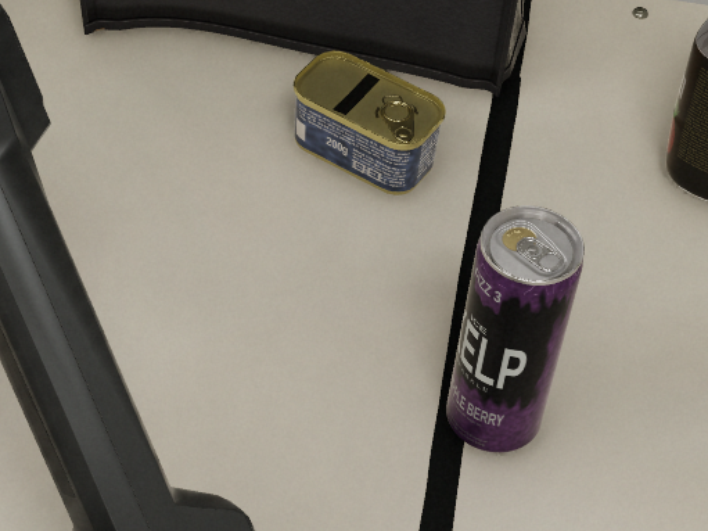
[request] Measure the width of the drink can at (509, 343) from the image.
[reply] roughly 5.6 cm
